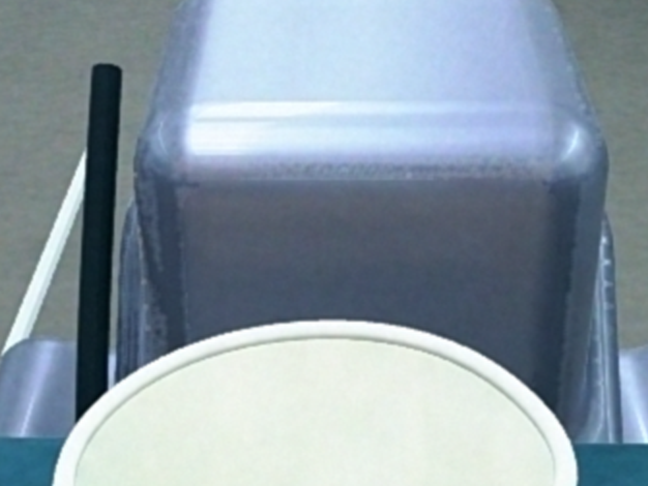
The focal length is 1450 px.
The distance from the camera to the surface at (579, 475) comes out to 451 mm.
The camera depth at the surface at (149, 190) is 627 mm.
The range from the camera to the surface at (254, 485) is 247 mm.
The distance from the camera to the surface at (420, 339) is 235 mm.
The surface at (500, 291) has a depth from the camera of 640 mm.
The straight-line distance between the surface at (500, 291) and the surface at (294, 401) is 406 mm.
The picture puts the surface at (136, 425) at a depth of 227 mm.
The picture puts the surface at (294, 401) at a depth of 243 mm.
